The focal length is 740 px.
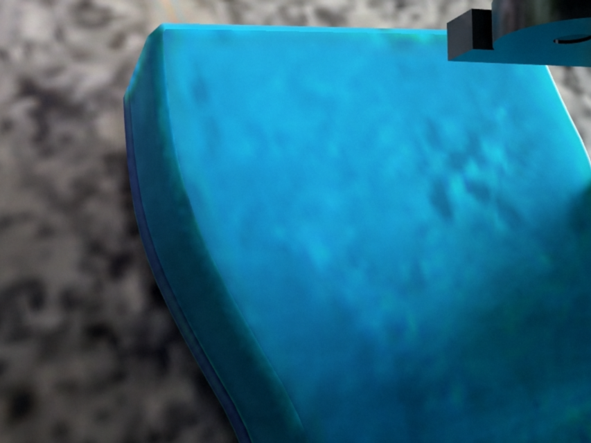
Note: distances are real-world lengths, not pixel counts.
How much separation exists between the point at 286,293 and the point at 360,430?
2.1 cm

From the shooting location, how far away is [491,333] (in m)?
0.111

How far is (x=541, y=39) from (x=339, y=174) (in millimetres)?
52

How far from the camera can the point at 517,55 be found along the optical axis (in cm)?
6.5

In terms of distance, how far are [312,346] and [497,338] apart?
0.030 meters

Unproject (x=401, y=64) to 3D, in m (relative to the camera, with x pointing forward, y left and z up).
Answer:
(0.121, -0.017, 0.026)

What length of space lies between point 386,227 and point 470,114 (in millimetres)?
28

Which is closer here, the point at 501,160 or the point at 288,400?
the point at 288,400

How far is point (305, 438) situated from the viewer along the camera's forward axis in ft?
0.312

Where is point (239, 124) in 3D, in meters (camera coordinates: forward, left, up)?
(0.106, 0.008, 0.014)

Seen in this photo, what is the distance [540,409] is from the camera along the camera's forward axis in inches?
4.34

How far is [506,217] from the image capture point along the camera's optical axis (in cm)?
11.9

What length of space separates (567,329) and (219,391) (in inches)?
2.17

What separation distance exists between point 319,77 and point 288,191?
0.80 inches

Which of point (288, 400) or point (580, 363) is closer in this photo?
point (288, 400)

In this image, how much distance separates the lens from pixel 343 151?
111mm

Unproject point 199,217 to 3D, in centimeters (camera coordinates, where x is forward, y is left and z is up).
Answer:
(9.9, 1.3, 0.1)

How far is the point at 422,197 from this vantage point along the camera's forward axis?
11.4cm

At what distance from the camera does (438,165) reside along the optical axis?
0.117 m

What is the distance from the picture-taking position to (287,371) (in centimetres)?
9.7
